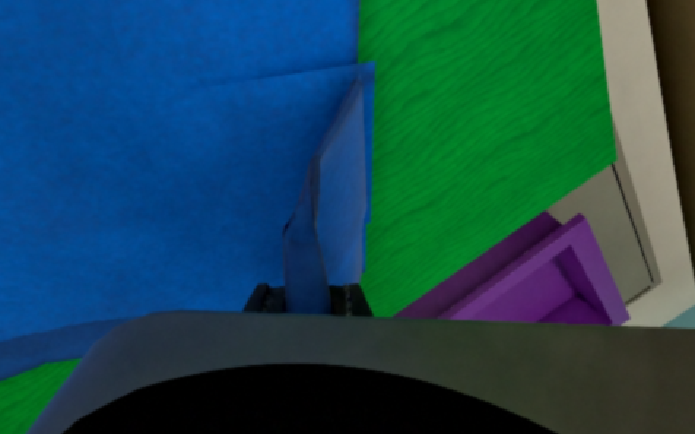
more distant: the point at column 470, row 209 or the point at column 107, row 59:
The point at column 470, row 209.
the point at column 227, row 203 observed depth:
6.4 inches.
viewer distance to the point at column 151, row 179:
5.7 inches.
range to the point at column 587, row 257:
16.4 inches.
